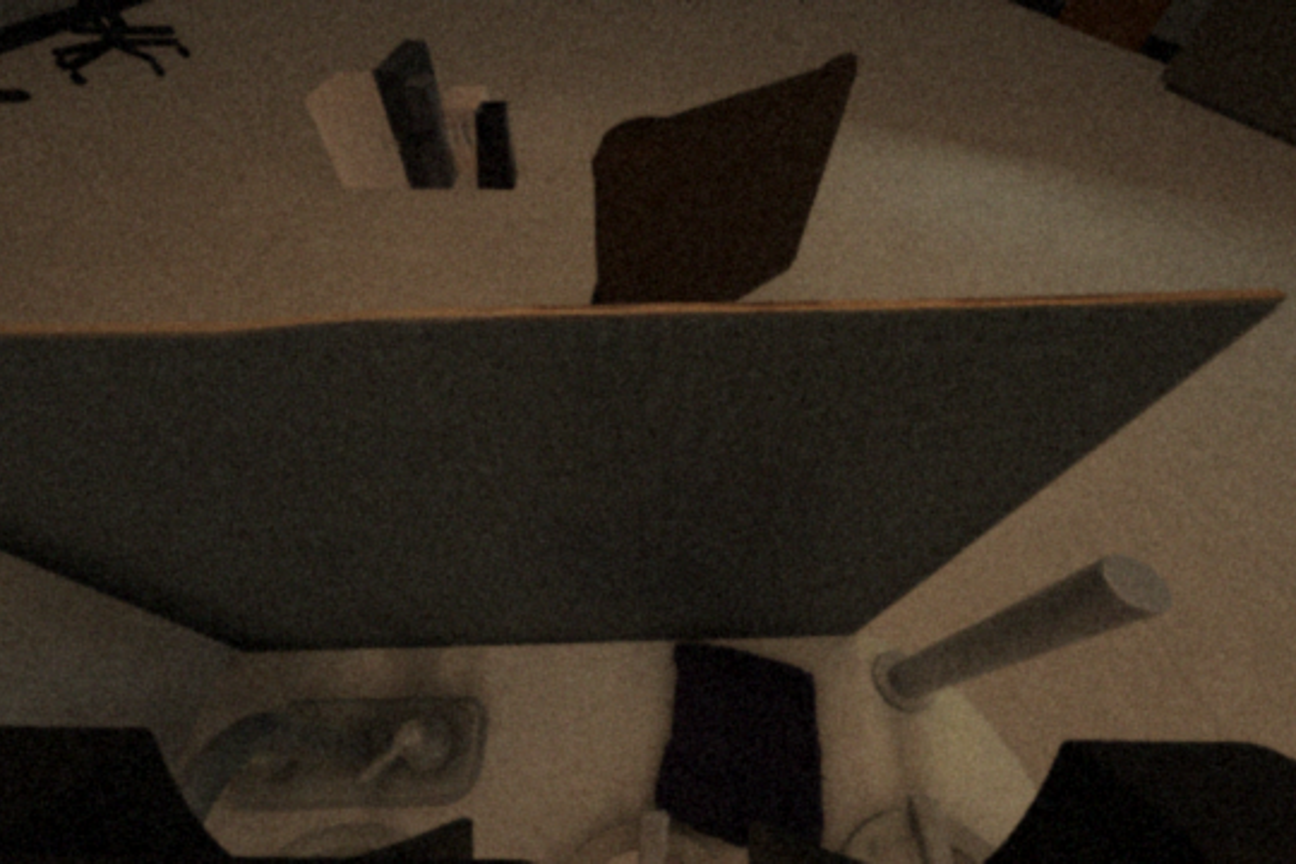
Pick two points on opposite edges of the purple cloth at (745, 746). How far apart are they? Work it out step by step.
Actual size ≈ 10.4 cm
Opposite edges: (667, 746), (820, 746)
Size in the image = 820 − 667 = 153 px
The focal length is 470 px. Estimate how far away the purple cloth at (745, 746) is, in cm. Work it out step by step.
Distance from the camera = focal length × actual size ÷ size in the image = 470 × 10.4 ÷ 153 = 31.9 cm
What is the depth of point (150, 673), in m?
0.30
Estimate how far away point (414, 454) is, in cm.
17.7
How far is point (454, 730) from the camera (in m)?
0.32
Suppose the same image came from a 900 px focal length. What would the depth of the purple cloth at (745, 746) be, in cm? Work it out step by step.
Distance from the camera = focal length × actual size ÷ size in the image = 900 × 10.4 ÷ 153 = 61.2 cm
